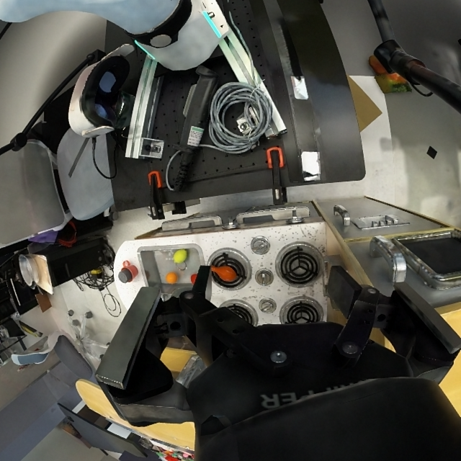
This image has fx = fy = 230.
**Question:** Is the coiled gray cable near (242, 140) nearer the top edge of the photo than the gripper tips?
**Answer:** Yes

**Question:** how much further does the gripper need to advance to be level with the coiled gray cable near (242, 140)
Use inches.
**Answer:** 9.8 in

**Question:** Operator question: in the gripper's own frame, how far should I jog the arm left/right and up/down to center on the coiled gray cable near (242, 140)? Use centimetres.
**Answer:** Left 1.3 cm, then up 11.2 cm

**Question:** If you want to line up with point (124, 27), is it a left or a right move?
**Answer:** Left

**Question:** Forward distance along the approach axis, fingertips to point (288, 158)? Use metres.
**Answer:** 0.289 m

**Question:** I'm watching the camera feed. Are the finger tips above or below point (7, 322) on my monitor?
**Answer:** Above

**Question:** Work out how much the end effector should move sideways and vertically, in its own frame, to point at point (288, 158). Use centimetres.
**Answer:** Right 7.7 cm, then up 8.4 cm

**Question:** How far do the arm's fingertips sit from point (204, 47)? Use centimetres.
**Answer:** 41.5 cm

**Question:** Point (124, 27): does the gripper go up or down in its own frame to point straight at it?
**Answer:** Up

